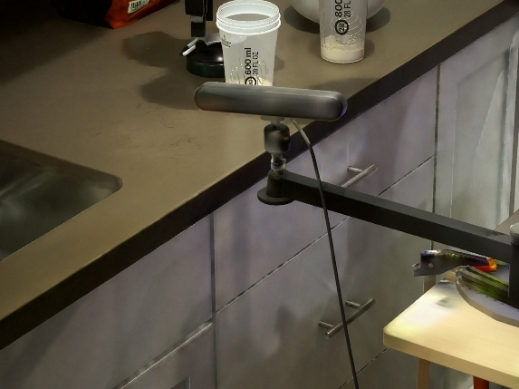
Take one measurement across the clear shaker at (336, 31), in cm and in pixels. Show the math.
True size ≈ 6.9 cm
Endpoints: (319, 31), (365, 31)
Size in pixels = 365 - 319 = 46 px
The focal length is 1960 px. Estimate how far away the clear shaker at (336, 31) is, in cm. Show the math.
Depth = focal length * true size / size in pixels = 1960 * 6.9 / 46 = 294.0 cm
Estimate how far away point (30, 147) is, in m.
2.706
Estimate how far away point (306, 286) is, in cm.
291.8
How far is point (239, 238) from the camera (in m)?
2.720
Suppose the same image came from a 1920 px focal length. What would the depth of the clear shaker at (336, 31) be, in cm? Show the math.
Depth = focal length * true size / size in pixels = 1920 * 6.9 / 46 = 288.0 cm
